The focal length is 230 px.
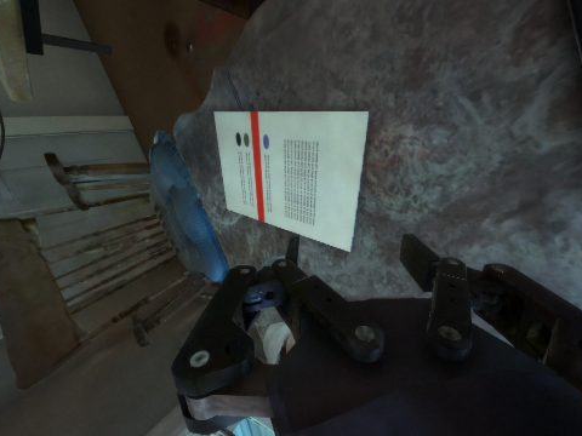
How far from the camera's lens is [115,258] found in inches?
63.00

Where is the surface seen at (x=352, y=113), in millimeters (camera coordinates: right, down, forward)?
(60, -101, 215)

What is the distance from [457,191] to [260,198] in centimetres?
23.9

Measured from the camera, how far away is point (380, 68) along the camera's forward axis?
0.193 metres

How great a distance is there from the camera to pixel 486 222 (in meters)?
0.181

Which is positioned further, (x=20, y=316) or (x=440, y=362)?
(x=20, y=316)

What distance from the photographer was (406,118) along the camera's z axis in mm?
193

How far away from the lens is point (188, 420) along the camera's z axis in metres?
0.071

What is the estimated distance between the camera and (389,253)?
0.244 m

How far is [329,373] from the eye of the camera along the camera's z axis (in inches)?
2.51

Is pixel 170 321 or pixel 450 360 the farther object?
pixel 170 321

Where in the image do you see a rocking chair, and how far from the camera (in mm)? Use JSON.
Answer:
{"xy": [55, 332], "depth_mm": 745}

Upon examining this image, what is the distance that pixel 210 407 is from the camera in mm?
69

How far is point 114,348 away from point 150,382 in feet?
2.228

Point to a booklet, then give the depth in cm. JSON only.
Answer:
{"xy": [315, 170], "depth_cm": 26.2}

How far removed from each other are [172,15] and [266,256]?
1.374 metres

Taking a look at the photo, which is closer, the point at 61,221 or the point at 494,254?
the point at 494,254

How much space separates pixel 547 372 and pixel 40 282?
112.4 cm

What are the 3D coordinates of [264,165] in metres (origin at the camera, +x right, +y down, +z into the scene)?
(-0.033, -0.072, 0.309)
